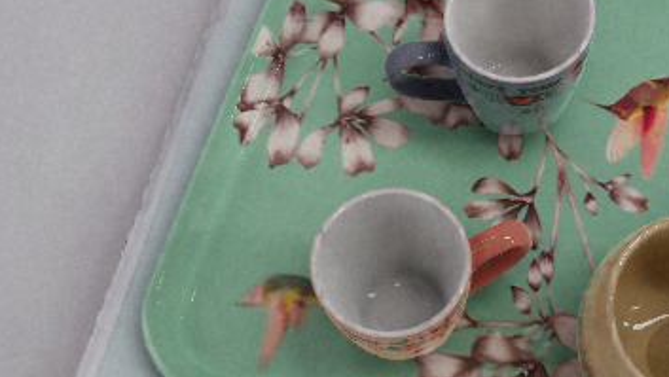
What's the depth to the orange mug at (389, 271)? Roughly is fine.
61 cm

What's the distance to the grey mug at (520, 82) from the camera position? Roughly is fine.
56 cm

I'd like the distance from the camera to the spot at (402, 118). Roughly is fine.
66 cm

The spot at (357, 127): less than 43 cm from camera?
no

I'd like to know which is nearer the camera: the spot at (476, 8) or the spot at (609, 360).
the spot at (609, 360)

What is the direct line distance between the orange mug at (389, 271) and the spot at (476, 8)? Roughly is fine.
14 cm

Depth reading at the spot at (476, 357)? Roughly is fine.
61 cm

